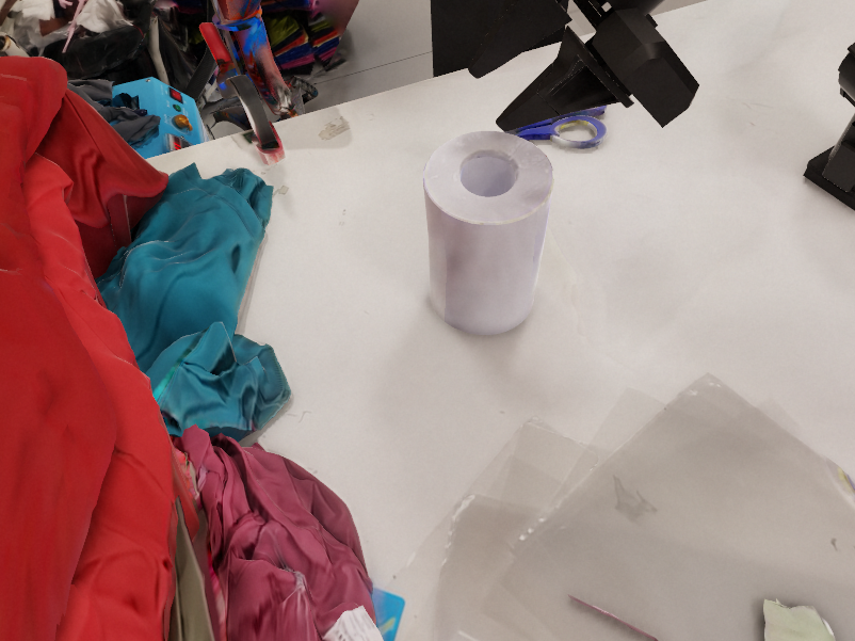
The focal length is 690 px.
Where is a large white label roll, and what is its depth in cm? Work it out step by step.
Pixel: (494, 237)
Endpoints: (427, 233), (545, 233)
Span in pixels = 545 - 427 = 118 px
Actual span: about 8.8 cm
Depth = focal length * actual span / span in pixels = 690 * 8.8 / 118 = 51.5 cm
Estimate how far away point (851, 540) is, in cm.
46.9
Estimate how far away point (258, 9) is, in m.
0.69
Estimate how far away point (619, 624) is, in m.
0.46
